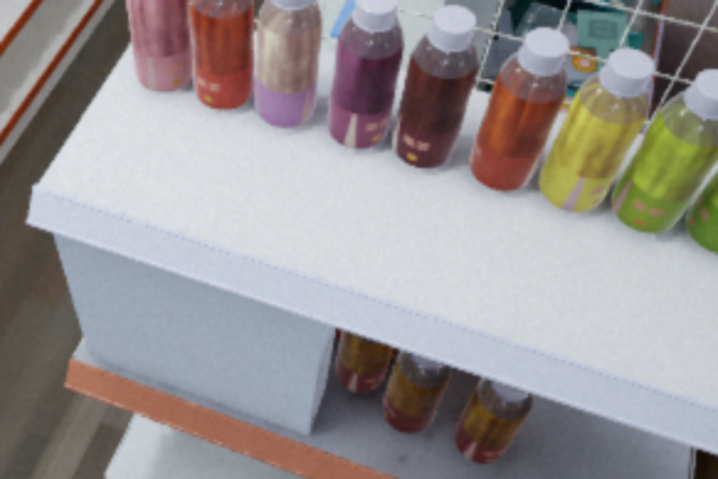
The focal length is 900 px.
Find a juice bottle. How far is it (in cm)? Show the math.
Location: (437, 58)
Endpoints: (405, 78), (470, 94)
Apparent size = √((470 - 405)² + (94 - 78)²) = 67 px
True size ≈ 6.1 cm
Depth = focal length × true size / apparent size = 900 × 6.1 / 67 = 81.9 cm
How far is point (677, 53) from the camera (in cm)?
292.4
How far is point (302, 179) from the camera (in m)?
0.902
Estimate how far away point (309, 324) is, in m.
0.875
